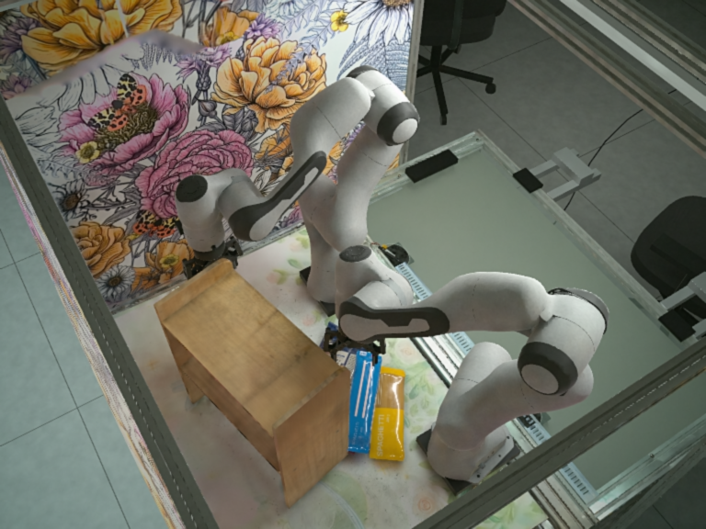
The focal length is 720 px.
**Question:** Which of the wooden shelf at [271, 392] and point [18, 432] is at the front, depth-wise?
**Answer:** The wooden shelf at [271, 392].

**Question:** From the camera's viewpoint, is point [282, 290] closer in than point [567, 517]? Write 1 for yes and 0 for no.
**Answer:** 0

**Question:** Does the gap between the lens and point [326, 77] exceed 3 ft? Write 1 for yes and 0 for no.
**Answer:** 1

